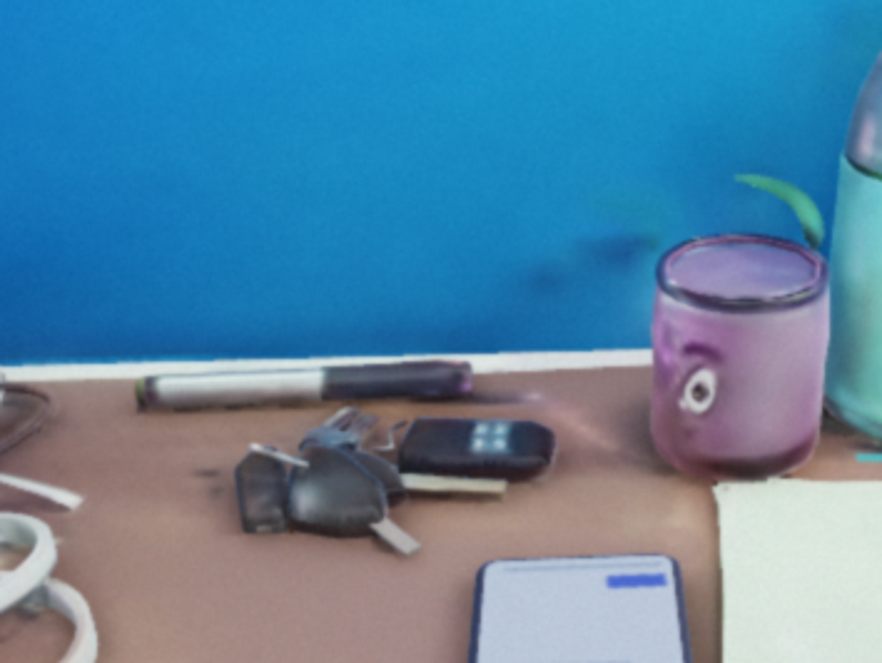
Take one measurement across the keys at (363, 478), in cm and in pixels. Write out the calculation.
Real span ≈ 9.4 cm
Opposite edges: (239, 461), (466, 493)
Span in pixels = sqrt((466 - 239)^2 + (493 - 461)^2) = 229 px
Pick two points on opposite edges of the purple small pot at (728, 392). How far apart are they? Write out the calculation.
Real span ≈ 6.9 cm
Opposite edges: (653, 381), (821, 386)
Span in pixels = sqrt((821 - 653)^2 + (386 - 381)^2) = 168 px
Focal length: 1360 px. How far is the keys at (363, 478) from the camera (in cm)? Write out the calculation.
Distance from the camera = focal length * real span / span in pixels = 1360 * 9.4 / 229 = 55.8 cm
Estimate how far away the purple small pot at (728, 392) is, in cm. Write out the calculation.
Distance from the camera = focal length * real span / span in pixels = 1360 * 6.9 / 168 = 55.9 cm
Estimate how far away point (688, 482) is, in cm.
56.6
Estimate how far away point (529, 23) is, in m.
0.583
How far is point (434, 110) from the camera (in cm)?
60.3
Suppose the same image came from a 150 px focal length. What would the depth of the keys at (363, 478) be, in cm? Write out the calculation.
Distance from the camera = focal length * real span / span in pixels = 150 * 9.4 / 229 = 6.2 cm
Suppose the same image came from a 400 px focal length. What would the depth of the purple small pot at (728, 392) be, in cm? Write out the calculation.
Distance from the camera = focal length * real span / span in pixels = 400 * 6.9 / 168 = 16.4 cm
